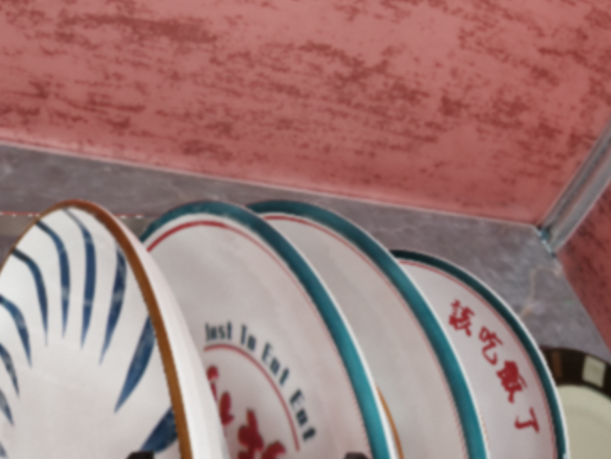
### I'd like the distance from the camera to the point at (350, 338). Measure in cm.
11.5 cm

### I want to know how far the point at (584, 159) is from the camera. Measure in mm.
625 mm

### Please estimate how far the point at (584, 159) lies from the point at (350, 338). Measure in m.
0.621 m

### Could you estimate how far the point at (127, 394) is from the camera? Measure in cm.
13.1 cm

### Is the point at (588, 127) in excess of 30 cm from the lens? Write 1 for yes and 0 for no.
1

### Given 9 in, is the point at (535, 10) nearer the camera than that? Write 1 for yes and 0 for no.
0

